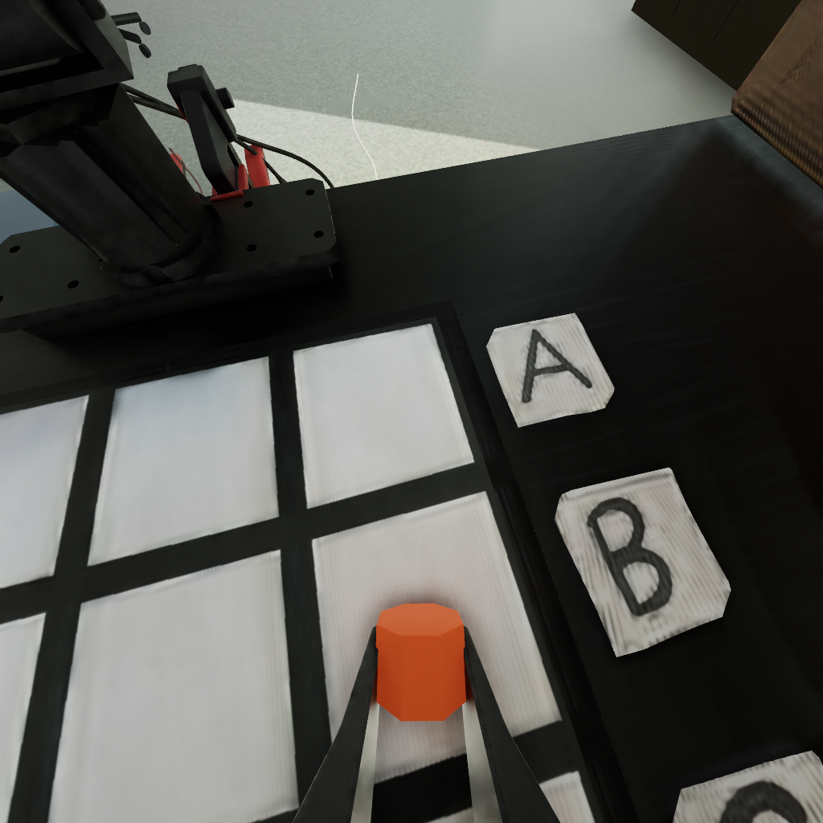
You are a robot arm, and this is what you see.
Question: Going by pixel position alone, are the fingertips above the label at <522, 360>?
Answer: No.

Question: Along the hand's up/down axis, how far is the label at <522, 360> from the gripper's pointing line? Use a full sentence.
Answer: The up/down move of the end effector in its own frame that lines it up with the label at <522, 360> is 98 mm up.

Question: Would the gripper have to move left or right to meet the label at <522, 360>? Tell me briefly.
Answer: Measured against the claw, the label at <522, 360> lies right.

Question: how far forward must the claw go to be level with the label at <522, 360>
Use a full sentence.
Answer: The gripper's remaining advance to be level with the label at <522, 360> is 77 mm.

